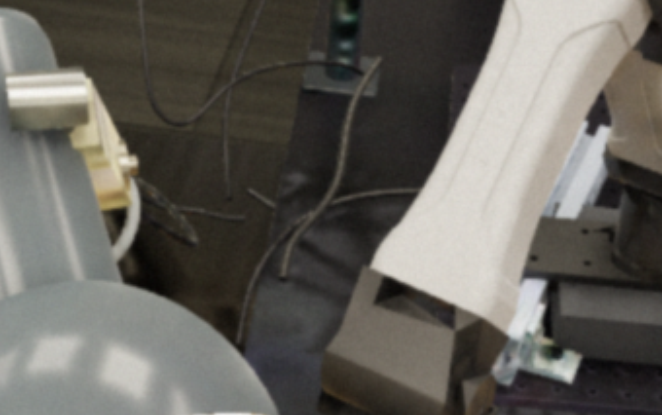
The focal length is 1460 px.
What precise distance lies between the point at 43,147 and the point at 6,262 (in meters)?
0.045

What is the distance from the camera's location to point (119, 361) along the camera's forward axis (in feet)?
1.438

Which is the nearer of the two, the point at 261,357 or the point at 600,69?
the point at 600,69

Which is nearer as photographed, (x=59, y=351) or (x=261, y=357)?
(x=59, y=351)

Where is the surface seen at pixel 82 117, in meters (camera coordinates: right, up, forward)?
(-0.084, 0.030, 0.498)

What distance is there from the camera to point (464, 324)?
685 mm

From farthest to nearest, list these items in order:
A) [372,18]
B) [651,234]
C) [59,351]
1. [372,18]
2. [651,234]
3. [59,351]

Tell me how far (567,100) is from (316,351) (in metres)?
0.438

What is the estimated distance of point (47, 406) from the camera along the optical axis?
0.426m

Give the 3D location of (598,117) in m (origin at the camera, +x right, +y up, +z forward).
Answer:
(0.247, 0.083, 1.350)

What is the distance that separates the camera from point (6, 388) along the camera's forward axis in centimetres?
43.1

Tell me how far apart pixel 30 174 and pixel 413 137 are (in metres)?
0.850

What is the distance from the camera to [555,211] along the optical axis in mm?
1162

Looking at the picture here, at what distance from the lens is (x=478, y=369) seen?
0.703 m

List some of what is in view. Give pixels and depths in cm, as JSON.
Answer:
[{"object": "desk lamp", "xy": [69, 408], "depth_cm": 42.6}]

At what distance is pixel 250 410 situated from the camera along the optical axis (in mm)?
456

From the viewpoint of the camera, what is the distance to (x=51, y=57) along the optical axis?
0.534 m

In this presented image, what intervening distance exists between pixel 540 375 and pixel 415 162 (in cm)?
28.7
